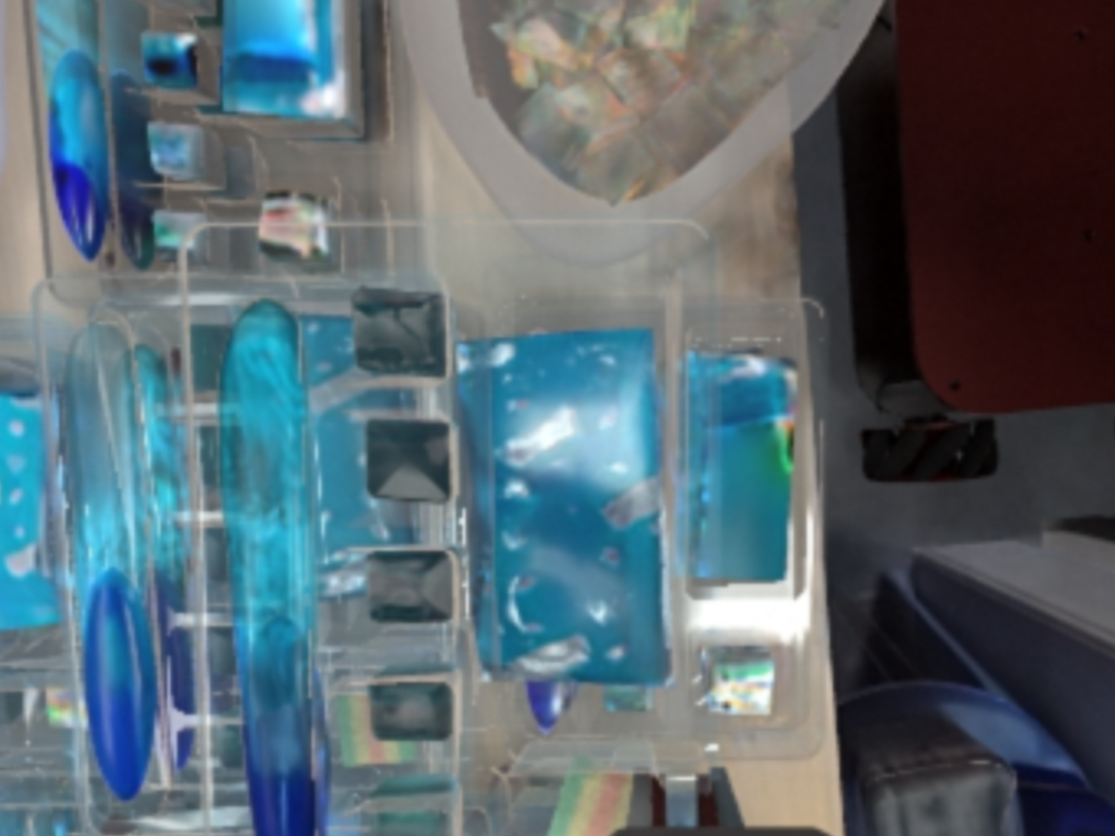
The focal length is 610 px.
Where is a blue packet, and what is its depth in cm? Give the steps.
Pixel: (565, 477)
Edge pixels: (576, 331), (586, 681)
Span in pixels = sqrt((586 - 576)^2 + (681 - 331)^2) = 350 px
Real span: about 7.4 cm
Distance from the camera = focal length * real span / span in pixels = 610 * 7.4 / 350 = 12.9 cm
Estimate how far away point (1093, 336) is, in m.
0.630
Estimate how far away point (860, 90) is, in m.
0.784
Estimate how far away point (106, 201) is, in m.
0.196
